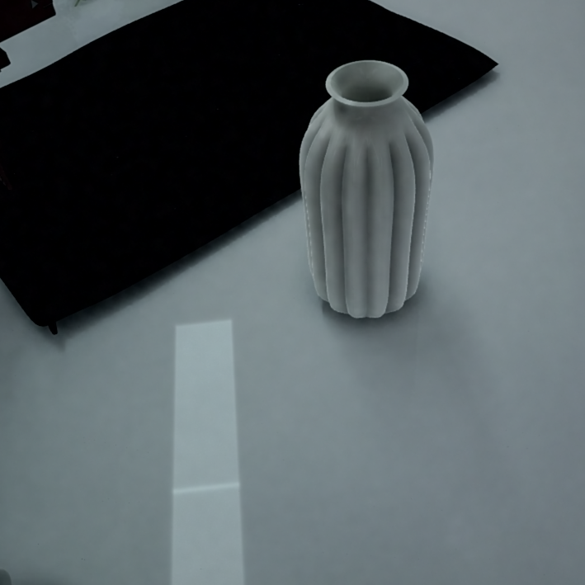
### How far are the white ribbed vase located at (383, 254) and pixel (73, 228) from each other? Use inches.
approximately 7.9in

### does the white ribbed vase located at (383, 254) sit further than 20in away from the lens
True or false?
false

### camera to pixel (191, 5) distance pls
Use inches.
approximately 24.6in

